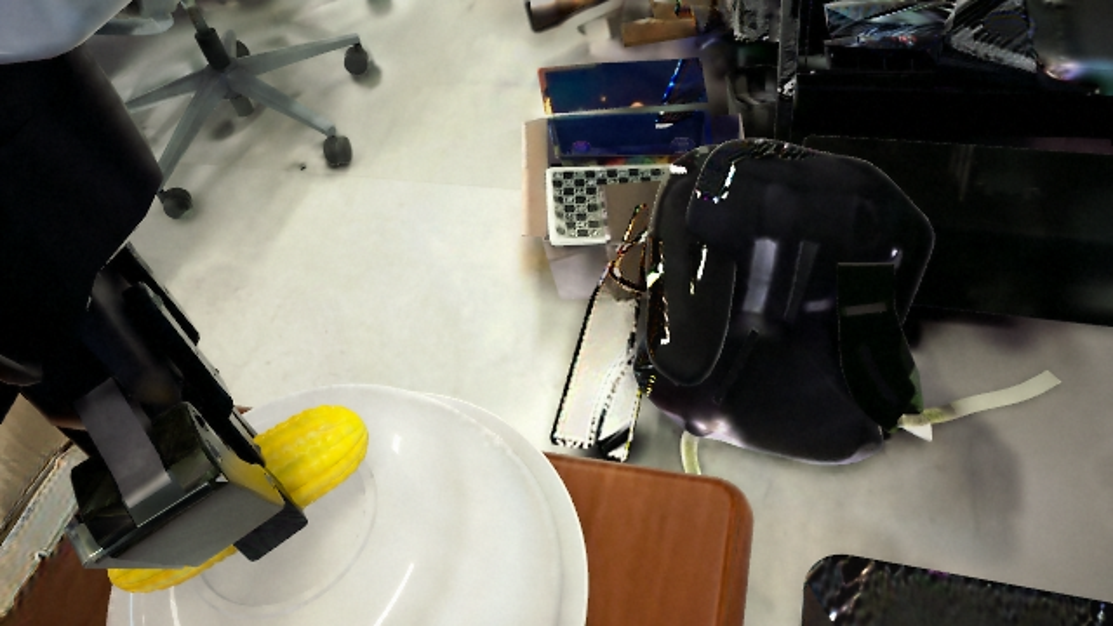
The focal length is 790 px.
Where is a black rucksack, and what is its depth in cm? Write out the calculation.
Position in the image: (835, 256)
Endpoints: (745, 139), (878, 451)
Size in pixels = √((878 - 745)² + (451 - 139)²) = 339 px
True size ≈ 48.5 cm
Distance from the camera = focal length × true size / size in pixels = 790 × 48.5 / 339 = 113.0 cm
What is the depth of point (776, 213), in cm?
101.3
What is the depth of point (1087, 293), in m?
1.217
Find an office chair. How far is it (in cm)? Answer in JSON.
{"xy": [219, 84], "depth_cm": 186.8}
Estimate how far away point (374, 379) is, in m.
1.418
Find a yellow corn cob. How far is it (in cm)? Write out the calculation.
Position in the image: (312, 444)
Endpoints: (294, 414), (341, 483)
Size in pixels = √((341 - 294)² + (483 - 414)²) = 83 px
True size ≈ 2.8 cm
Distance from the camera = focal length × true size / size in pixels = 790 × 2.8 / 83 = 26.7 cm
